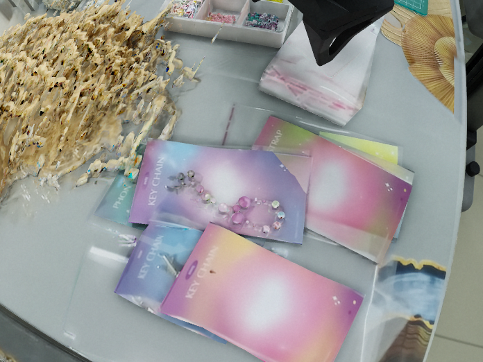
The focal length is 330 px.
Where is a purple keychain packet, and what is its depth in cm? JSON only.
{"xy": [237, 186], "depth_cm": 28.7}
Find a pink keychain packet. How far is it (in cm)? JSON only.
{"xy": [213, 281], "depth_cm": 26.2}
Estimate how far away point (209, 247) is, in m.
0.265
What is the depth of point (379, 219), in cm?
26.3
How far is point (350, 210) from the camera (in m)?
0.269
